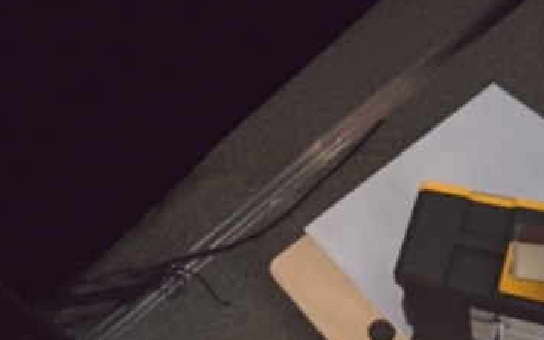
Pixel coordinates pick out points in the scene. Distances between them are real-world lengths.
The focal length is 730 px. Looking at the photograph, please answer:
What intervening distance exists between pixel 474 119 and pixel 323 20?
3.224ft

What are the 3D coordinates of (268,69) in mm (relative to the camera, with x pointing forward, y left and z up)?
(2304, 10, 317)

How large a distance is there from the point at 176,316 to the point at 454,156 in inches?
38.70

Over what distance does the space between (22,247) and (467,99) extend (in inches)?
53.41

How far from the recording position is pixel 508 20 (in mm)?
2331

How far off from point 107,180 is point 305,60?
764mm

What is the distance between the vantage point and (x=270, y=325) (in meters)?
1.958

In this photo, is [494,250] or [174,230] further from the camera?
[174,230]

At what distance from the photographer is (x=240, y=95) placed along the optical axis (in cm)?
227.7

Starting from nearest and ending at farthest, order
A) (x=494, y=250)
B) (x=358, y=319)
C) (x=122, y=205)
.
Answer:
1. (x=494, y=250)
2. (x=358, y=319)
3. (x=122, y=205)

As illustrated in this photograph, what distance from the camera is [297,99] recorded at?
93.34 inches

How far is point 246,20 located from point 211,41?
0.435 ft

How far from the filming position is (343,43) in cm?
245.6

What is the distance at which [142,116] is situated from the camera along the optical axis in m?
2.041

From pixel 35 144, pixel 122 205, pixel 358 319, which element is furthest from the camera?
pixel 122 205

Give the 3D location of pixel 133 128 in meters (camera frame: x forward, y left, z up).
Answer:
(2.042, 0.388, 0.115)

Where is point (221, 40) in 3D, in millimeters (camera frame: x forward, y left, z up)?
(2103, 145, 372)

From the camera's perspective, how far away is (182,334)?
79.10 inches

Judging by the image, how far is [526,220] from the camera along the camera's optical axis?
978 millimetres

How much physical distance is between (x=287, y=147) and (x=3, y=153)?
86.3 cm

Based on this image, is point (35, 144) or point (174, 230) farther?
point (174, 230)

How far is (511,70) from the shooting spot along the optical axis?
7.281 ft

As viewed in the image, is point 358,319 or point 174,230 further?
point 174,230
